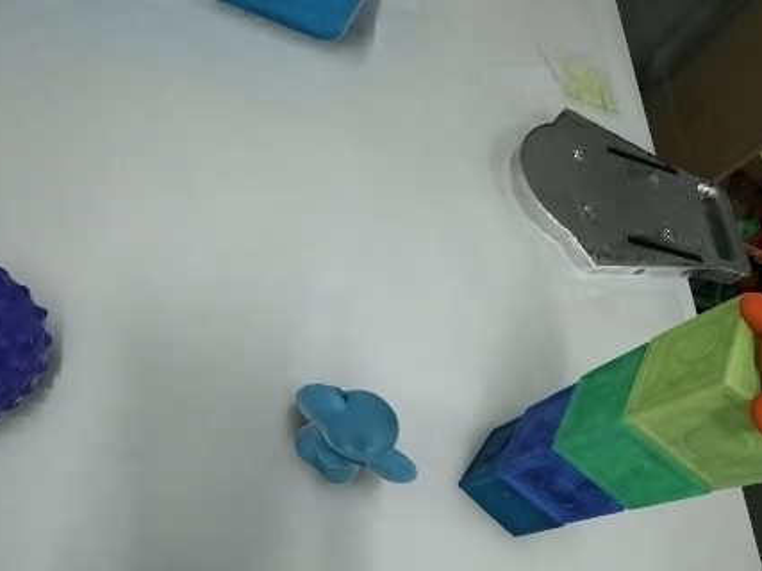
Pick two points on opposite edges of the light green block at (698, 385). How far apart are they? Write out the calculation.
Actual span ≈ 7.5 cm
Opposite edges: (667, 330), (753, 483)
Span in pixels = √((753 - 667)² + (483 - 330)²) = 176 px
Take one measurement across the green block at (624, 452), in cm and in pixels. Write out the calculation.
Actual span ≈ 7.5 cm
Opposite edges: (590, 371), (647, 506)
Span in pixels = √((647 - 590)² + (506 - 371)²) = 147 px
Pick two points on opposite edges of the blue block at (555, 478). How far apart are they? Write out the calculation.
Actual span ≈ 7.3 cm
Opposite edges: (529, 407), (572, 522)
Span in pixels = √((572 - 529)² + (522 - 407)²) = 123 px
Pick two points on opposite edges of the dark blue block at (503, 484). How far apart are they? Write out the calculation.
Actual span ≈ 6.8 cm
Opposite edges: (486, 438), (522, 535)
Span in pixels = √((522 - 486)² + (535 - 438)²) = 103 px
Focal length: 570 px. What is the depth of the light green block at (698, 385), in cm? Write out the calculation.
Distance = focal length × actual span / span in pixels = 570 × 7.5 / 176 = 24.3 cm
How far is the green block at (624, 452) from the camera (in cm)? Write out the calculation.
Distance = focal length × actual span / span in pixels = 570 × 7.5 / 147 = 29.1 cm
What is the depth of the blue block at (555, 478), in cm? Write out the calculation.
Distance = focal length × actual span / span in pixels = 570 × 7.3 / 123 = 33.8 cm
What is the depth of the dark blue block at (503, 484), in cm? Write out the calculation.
Distance = focal length × actual span / span in pixels = 570 × 6.8 / 103 = 37.6 cm
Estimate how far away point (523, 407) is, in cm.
43.7
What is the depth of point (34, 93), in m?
0.386
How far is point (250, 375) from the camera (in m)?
0.364
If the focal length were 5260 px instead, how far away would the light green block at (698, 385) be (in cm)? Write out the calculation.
Distance = focal length × actual span / span in pixels = 5260 × 7.5 / 176 = 224.1 cm
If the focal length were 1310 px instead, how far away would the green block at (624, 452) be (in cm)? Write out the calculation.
Distance = focal length × actual span / span in pixels = 1310 × 7.5 / 147 = 66.8 cm
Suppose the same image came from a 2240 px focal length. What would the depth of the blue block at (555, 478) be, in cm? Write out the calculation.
Distance = focal length × actual span / span in pixels = 2240 × 7.3 / 123 = 132.9 cm
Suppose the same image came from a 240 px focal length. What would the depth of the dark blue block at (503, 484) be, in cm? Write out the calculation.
Distance = focal length × actual span / span in pixels = 240 × 6.8 / 103 = 15.8 cm
